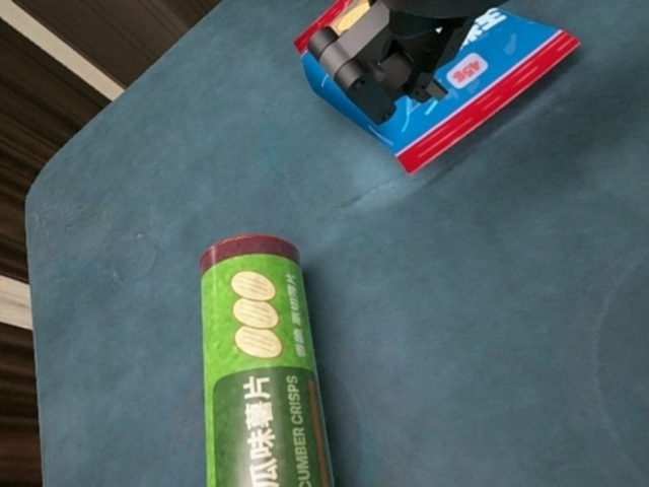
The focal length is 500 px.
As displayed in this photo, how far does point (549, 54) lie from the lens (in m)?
0.31

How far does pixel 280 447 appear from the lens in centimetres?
24.3

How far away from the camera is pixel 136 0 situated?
3.259 feet

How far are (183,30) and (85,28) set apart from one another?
0.664ft

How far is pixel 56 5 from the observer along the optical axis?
2.975 feet

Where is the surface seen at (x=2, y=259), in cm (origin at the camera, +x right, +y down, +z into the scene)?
(-46.1, 2.2, 72.0)

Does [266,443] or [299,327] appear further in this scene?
[299,327]

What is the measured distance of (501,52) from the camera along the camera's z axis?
0.32 meters

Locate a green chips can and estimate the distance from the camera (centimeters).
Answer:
(255,295), 28.6 centimeters

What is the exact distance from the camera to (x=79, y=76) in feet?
3.17

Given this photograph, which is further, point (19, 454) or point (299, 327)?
point (19, 454)

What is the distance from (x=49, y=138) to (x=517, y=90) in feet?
2.67

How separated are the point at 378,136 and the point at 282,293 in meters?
0.12

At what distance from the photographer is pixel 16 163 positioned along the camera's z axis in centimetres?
78.9

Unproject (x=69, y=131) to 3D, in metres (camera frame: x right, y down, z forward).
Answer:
(-0.459, -0.202, 0.906)

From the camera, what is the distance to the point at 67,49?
93.9 cm

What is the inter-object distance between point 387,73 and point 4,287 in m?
0.69

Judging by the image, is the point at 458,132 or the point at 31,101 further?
the point at 31,101
